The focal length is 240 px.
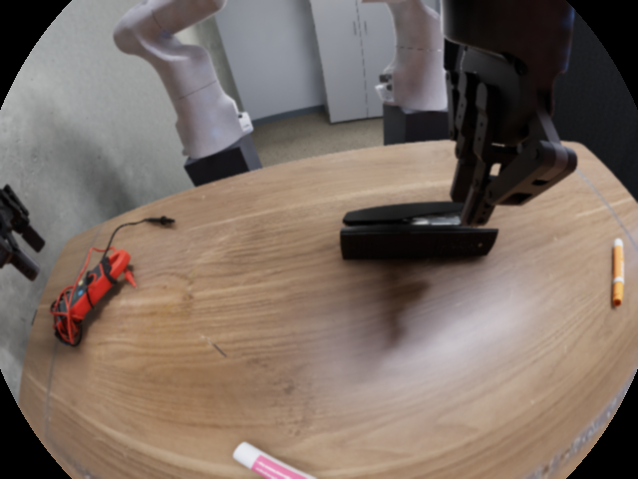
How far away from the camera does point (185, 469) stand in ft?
0.372

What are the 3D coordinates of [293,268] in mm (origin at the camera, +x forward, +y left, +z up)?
(235, 25, -29)

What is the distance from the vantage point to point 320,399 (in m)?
0.154

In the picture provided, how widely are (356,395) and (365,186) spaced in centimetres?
23.9

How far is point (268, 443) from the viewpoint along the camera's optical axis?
133mm

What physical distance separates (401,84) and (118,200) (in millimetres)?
969

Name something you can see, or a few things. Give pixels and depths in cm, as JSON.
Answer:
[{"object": "stapler", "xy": [447, 239], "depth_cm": 19.4}, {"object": "pink marker", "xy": [252, 454], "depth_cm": 11.6}]

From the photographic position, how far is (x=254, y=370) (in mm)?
175

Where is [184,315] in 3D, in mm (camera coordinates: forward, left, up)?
(217, 144, -82)

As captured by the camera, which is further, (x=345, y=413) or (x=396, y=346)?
(x=396, y=346)

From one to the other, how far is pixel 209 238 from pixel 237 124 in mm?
301

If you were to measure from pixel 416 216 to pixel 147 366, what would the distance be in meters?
0.320

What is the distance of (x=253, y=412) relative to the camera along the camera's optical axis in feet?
0.496

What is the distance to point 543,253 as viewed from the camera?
0.186 m

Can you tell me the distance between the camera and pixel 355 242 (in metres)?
0.210

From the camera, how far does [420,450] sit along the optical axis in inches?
4.46

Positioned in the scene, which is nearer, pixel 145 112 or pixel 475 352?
pixel 475 352

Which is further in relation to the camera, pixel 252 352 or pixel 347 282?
pixel 347 282
